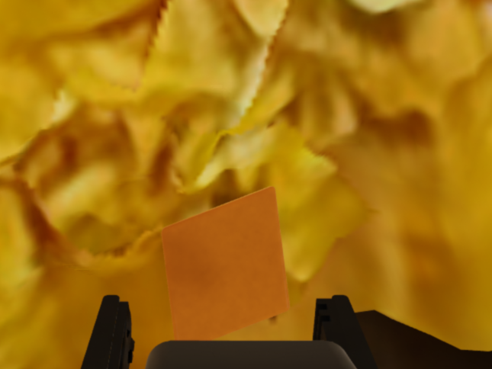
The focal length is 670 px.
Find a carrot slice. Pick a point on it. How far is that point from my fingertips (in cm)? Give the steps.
Where the fingertips would meet: pixel (225, 324), depth ≈ 15.6 cm
Carrot slice: pixel (205, 265), depth ≈ 18.1 cm
Forward = object depth − fingertip depth = 18.1 − 15.6 = 2.5 cm
Right of the fingertips ≈ -0.4 cm
Down from the fingertips ≈ -1.0 cm
Total distance = √(forward² + right² + down²) = √(2.5² + (-0.4)² + (-1.0)²) = 2.7 cm
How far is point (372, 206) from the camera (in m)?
0.18
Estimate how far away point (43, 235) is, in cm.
18.0
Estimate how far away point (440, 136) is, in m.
0.17
